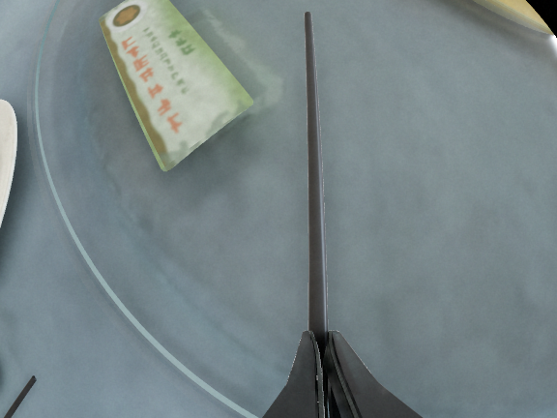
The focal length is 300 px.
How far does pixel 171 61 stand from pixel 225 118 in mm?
54

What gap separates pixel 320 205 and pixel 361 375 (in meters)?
0.062

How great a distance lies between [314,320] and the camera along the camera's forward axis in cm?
9.7

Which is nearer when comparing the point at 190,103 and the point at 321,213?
the point at 321,213

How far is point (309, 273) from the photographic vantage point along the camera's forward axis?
0.103 meters

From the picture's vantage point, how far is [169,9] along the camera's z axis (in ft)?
0.513

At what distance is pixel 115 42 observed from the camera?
0.500ft

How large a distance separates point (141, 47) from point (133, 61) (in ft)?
0.036

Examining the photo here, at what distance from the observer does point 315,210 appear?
0.108 metres

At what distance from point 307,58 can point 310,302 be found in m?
0.109

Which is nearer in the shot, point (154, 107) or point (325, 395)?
point (325, 395)

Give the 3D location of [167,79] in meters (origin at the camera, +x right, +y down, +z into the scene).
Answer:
(-0.058, -0.067, 0.139)

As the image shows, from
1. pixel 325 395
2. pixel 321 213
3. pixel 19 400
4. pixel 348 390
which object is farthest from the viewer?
pixel 19 400

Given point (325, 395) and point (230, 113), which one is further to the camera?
point (230, 113)

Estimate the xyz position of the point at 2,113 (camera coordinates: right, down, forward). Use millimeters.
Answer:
(-249, -83, 177)

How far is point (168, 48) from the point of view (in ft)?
0.476

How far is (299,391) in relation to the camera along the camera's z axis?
6.1 cm

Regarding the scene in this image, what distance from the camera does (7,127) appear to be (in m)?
0.174

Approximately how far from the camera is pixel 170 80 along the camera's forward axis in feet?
0.454

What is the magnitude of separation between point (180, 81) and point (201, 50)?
0.023 m

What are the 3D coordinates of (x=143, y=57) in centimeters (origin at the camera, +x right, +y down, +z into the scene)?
(-7.9, -8.6, 14.5)

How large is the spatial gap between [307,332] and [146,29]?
0.189 metres

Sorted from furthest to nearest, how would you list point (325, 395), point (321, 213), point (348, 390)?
point (321, 213), point (325, 395), point (348, 390)
